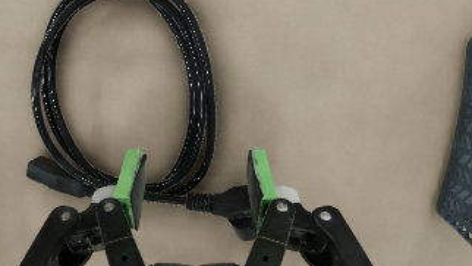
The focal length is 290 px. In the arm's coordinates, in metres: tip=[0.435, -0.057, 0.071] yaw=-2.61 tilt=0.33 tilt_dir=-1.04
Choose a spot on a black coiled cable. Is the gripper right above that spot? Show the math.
Black coiled cable: pixel (195, 49)
Spot straight below the gripper: (197, 141)
Gap right in the picture ≈ -0.001 m
Gap up in the picture ≈ 0.061 m
Picture right, in the arm's axes = (cos(yaw), sin(yaw)) = (cos(-2.61), sin(-2.61)) = (-0.862, -0.507)
Picture up, in the arm's axes = (-sin(yaw), cos(yaw)) = (0.507, -0.862)
Move = gap right × picture right + gap up × picture up = -0.001 × (-0.862, -0.507) + 0.061 × (0.507, -0.862) = (0.032, -0.052) m
New position = tip + move = (0.435, -0.057) + (0.032, -0.052) = (0.467, -0.109) m
Length of the move = √(0.032² + (-0.052)²) = 0.061 m
Lined up (within 0.02 m)? 0.061 ≥ 0.02, so no
